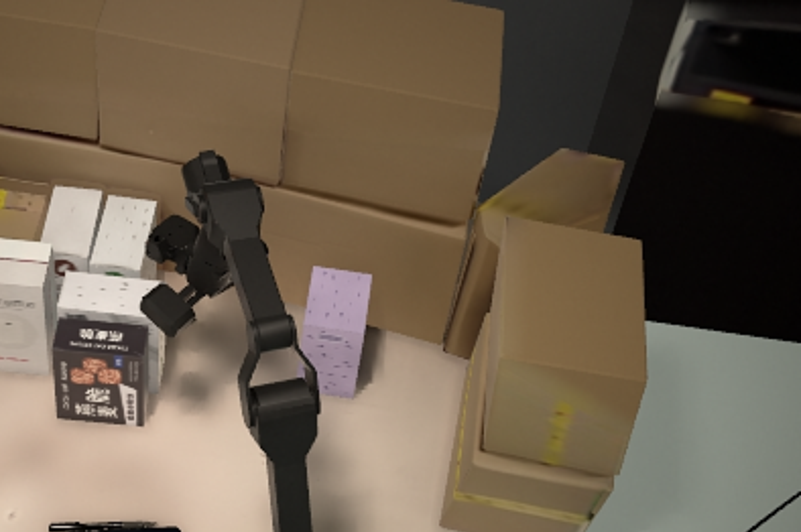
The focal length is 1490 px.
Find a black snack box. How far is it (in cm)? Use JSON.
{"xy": [112, 358], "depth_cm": 195.4}
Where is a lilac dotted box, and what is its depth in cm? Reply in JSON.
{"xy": [326, 352], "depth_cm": 205.1}
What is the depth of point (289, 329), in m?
1.635
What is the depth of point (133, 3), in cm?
198.3
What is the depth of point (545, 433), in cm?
184.5
